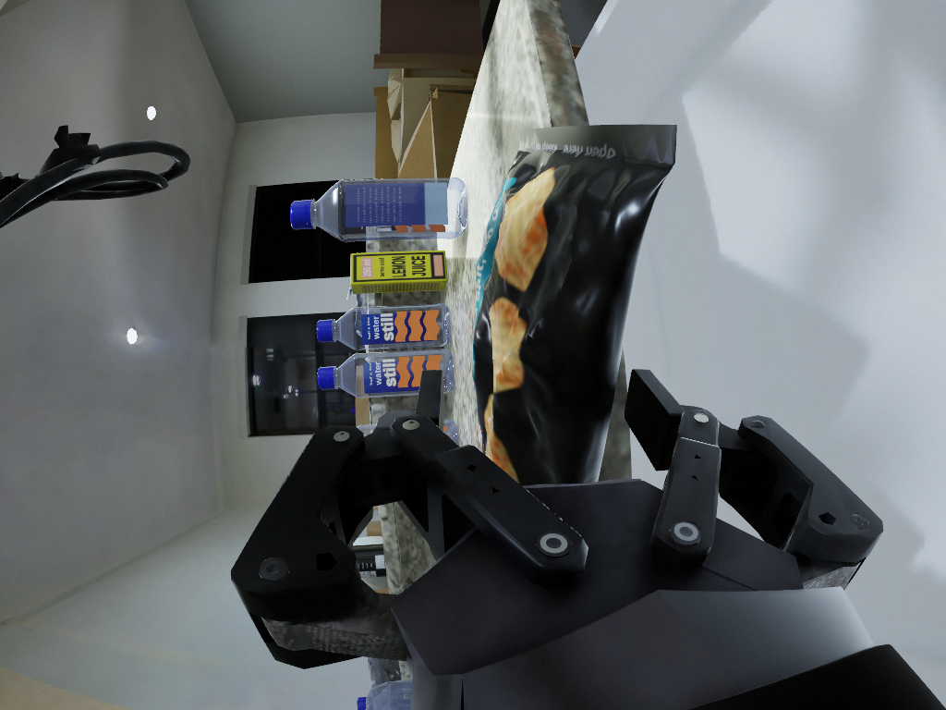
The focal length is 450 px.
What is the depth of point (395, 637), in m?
0.066
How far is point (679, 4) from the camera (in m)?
0.198
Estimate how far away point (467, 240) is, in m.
0.455
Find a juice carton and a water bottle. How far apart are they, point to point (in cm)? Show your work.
Juice carton: at (412, 275), depth ≈ 61.1 cm
Water bottle: at (382, 379), depth ≈ 57.6 cm
Offset in the image plane ≈ 14.6 cm
Depth offset = 61.1 − 57.6 = 3.5 cm
Distance = √(offset in the image plane² + depth offset²) = √(14.6² + 3.5²) = 15.0 cm
